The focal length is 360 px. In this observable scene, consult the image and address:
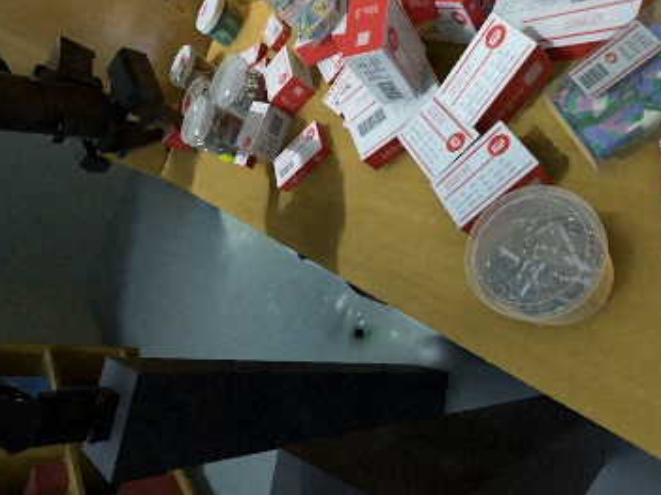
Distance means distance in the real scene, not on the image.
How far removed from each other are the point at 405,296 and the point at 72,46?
498mm

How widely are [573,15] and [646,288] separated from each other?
159 millimetres

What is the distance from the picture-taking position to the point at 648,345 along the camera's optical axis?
0.417 ft

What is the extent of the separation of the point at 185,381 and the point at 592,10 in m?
0.620

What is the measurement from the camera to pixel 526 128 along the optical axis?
202 millimetres

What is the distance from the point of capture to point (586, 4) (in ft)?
0.596

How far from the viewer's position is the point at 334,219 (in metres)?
0.314

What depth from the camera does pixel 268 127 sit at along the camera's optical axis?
15.66 inches

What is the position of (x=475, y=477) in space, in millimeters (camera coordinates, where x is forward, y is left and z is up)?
(254, -122, -188)

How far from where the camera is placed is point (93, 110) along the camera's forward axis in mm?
486

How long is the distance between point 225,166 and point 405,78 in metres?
0.323

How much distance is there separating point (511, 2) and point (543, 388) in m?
0.238

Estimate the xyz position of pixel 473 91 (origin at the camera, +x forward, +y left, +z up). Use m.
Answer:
(0.200, -0.088, 0.090)

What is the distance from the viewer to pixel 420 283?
0.229m

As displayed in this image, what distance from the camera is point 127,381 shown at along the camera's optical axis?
557 mm

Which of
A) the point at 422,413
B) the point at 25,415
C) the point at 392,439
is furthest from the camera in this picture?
the point at 422,413

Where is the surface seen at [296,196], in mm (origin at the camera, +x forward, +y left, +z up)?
(366, 21, 47)

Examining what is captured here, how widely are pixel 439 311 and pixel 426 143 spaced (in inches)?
4.18

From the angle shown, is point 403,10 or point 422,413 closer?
point 403,10

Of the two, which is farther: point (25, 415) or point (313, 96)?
point (25, 415)

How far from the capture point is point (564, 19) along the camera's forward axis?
190 mm

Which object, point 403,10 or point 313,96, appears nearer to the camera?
point 403,10

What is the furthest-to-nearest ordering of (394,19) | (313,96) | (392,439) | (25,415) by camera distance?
1. (25,415)
2. (313,96)
3. (392,439)
4. (394,19)
